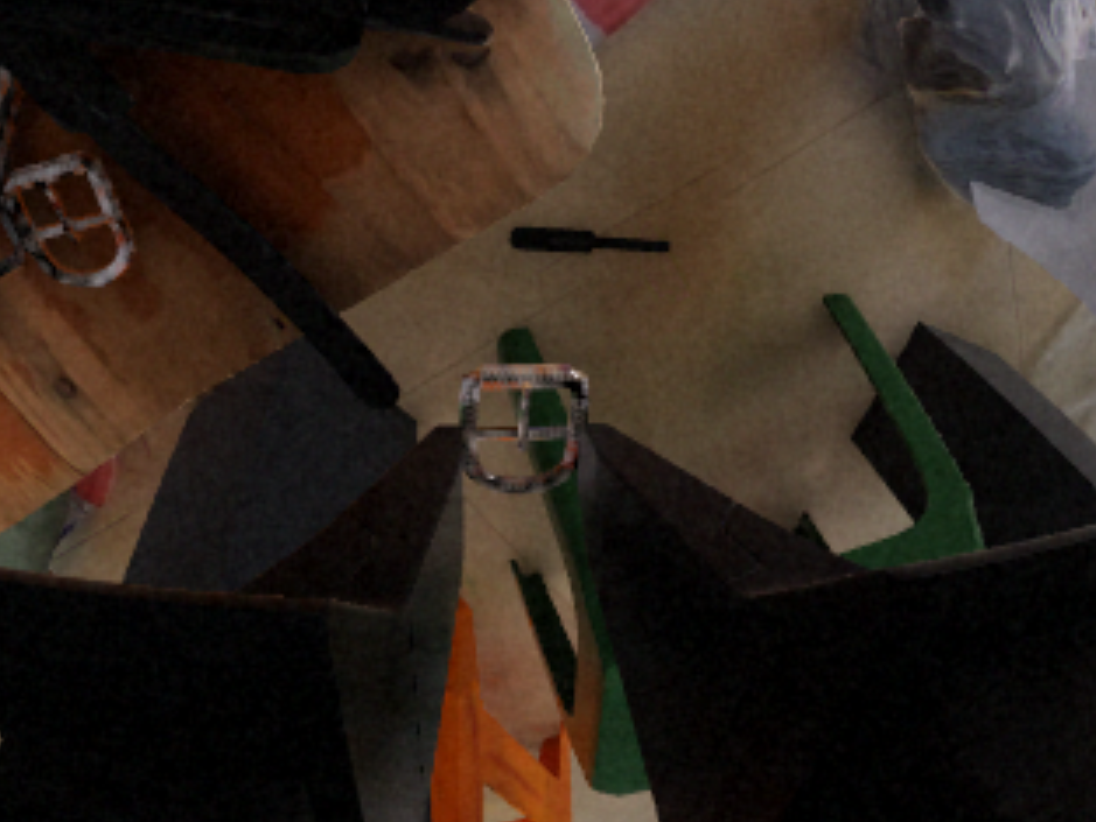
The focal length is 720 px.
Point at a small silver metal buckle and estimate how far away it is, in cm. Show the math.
Position in the image: (579, 379)
Edge pixels: (462, 428), (584, 428)
Size in the image = 584 - 462 = 122 px
True size ~ 1.8 cm
Depth = focal length * true size / size in the image = 720 * 1.8 / 122 = 10.6 cm
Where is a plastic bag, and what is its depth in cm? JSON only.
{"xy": [1048, 169], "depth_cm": 36.6}
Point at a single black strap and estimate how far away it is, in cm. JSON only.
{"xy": [533, 236], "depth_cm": 52.8}
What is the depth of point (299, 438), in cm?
44.1
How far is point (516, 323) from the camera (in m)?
0.57
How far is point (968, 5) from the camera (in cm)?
33.4
